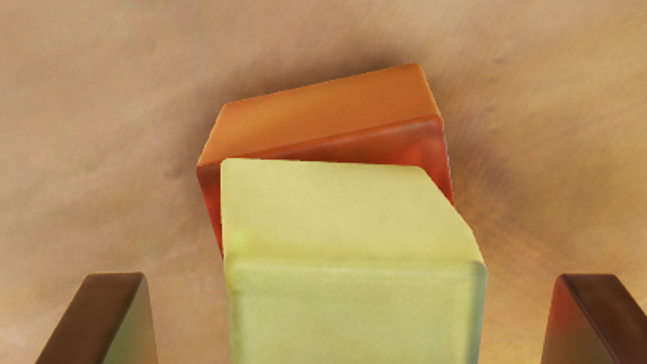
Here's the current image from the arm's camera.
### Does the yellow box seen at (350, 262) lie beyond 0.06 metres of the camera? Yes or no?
Yes.

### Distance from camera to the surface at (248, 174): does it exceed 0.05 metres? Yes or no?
Yes.

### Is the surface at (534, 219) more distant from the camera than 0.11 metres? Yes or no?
Yes.

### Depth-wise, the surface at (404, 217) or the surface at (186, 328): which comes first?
The surface at (404, 217).

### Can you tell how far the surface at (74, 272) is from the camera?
0.142 metres.

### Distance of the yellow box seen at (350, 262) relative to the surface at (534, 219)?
0.074 metres.

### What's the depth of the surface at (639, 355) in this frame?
0.070 metres.

